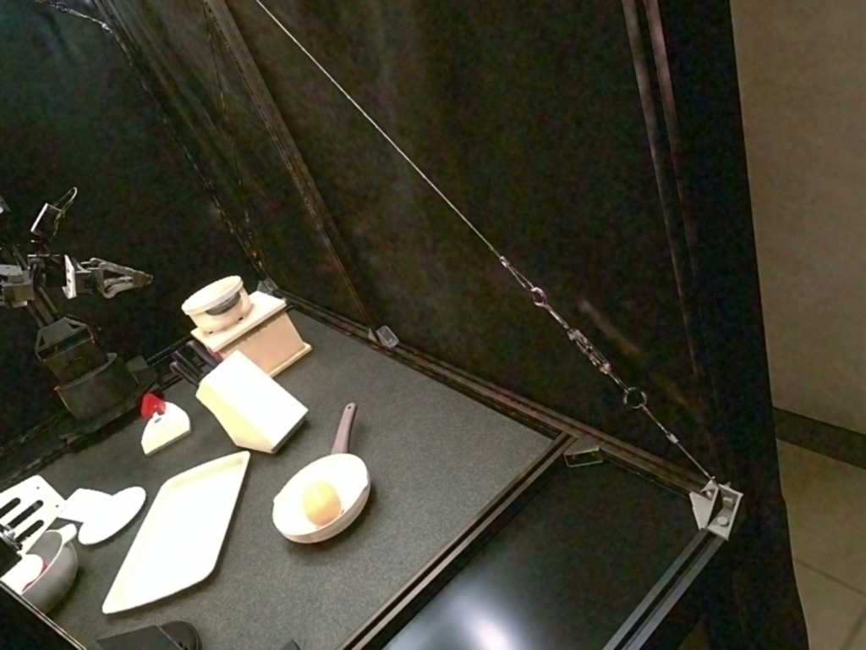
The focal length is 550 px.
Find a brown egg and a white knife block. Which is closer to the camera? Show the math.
Brown egg: at (326, 509), depth ≈ 60.6 cm
White knife block: at (255, 420), depth ≈ 77.5 cm
Depths: 60.6 < 77.5
Answer: brown egg
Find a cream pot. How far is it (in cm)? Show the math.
Position in the image: (205, 312)
Edge pixels: (192, 318), (245, 291)
Span in pixels = sqrt((245 - 192)^2 + (318 - 291)^2) = 59 px
Actual span ≈ 10.3 cm
Depth = focal length * actual span / span in pixels = 550 * 10.3 / 59 = 96.0 cm
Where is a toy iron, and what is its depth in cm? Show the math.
Position in the image: (159, 432)
Edge pixels: (147, 424), (190, 424)
Span in pixels = 190 - 147 = 43 px
Actual span ≈ 7.3 cm
Depth = focal length * actual span / span in pixels = 550 * 7.3 / 43 = 93.4 cm
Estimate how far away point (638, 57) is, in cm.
28.9
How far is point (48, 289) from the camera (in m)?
1.22
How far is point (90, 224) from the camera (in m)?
1.20
